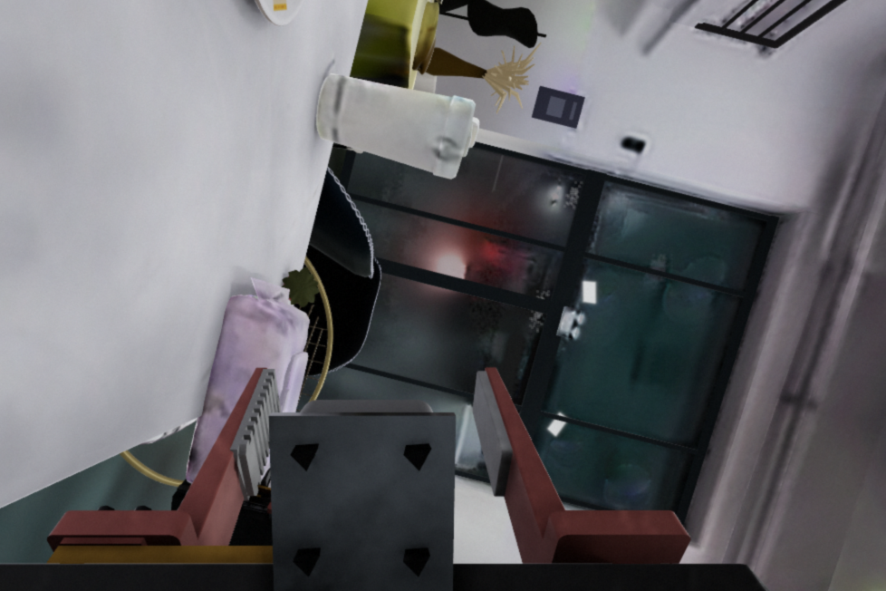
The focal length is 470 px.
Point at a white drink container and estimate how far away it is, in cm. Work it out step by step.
Position in the image: (351, 123)
Opposite edges: (318, 103), (442, 135)
Apparent size = sqrt((442 - 318)^2 + (135 - 103)^2) = 128 px
True size ≈ 13.4 cm
Depth = focal length * true size / apparent size = 470 * 13.4 / 128 = 49.2 cm
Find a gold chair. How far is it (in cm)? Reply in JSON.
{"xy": [319, 385], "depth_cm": 115.6}
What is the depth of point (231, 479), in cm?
12.5
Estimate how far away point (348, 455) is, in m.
0.068
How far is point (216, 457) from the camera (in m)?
0.124
